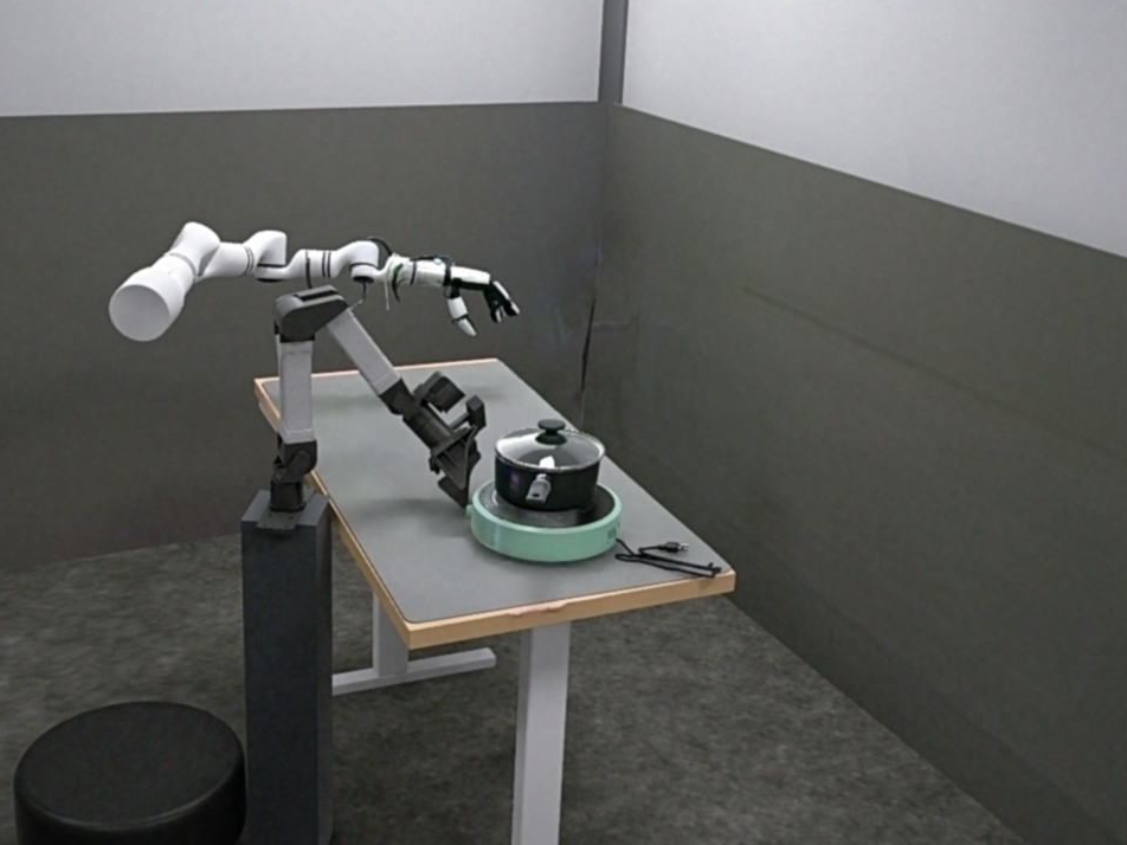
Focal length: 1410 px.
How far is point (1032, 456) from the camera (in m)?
2.884
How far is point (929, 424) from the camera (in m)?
3.158
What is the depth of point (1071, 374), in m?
2.768
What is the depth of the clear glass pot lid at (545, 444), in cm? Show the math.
Actual size ≈ 19.4 cm
Opposite edges: (496, 444), (602, 444)
Apparent size = 602 − 496 = 106 px
Distance from the camera = focal length × actual size / apparent size = 1410 × 19.4 / 106 = 258.1 cm
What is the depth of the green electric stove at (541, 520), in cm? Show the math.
Actual size ≈ 27.4 cm
Opposite edges: (467, 518), (620, 524)
Apparent size = √((620 − 467)² + (524 − 518)²) = 153 px
Distance from the camera = focal length × actual size / apparent size = 1410 × 27.4 / 153 = 252.5 cm
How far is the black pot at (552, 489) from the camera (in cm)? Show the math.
Actual size ≈ 18.4 cm
Opposite edges: (494, 475), (596, 488)
Apparent size = √((596 − 494)² + (488 − 475)²) = 103 px
Distance from the camera = focal length × actual size / apparent size = 1410 × 18.4 / 103 = 251.9 cm
